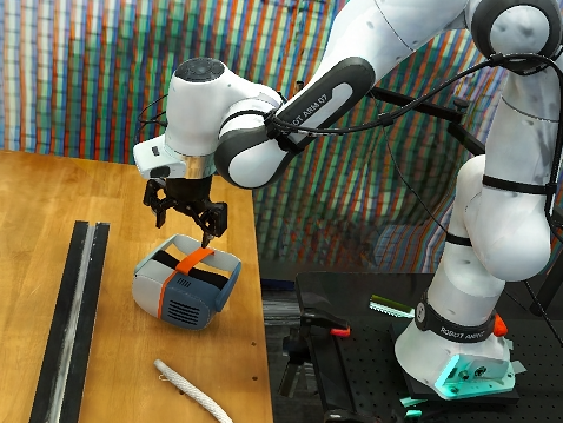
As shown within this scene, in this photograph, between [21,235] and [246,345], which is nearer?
[246,345]

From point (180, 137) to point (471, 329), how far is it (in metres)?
0.572

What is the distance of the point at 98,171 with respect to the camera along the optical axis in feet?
5.250

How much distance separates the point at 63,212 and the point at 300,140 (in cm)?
73.1

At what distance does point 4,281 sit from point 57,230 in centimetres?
17.7

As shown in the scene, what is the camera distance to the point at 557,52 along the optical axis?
2.820ft

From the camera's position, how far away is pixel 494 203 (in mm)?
970

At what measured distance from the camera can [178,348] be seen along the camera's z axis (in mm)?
1208

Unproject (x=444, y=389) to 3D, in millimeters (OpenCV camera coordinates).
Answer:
(284, 310, 1177)

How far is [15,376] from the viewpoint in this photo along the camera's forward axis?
109.1cm

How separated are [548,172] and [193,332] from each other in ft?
2.212

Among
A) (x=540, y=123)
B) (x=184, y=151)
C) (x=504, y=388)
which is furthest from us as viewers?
(x=504, y=388)

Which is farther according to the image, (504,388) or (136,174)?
(136,174)

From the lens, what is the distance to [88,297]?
1.185 metres

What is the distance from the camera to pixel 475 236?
3.285ft

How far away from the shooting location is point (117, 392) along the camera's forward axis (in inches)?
43.48

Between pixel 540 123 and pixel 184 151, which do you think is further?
pixel 184 151

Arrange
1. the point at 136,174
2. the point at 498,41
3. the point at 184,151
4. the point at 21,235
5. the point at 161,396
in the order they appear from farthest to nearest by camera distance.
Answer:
the point at 136,174, the point at 21,235, the point at 161,396, the point at 184,151, the point at 498,41

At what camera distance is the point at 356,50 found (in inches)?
34.34

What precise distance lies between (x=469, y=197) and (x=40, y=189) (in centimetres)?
94.1

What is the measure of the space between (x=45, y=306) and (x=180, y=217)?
391mm

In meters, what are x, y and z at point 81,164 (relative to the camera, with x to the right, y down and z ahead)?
(-0.476, -0.112, 1.610)

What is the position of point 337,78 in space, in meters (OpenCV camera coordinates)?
(0.073, -0.173, 0.871)
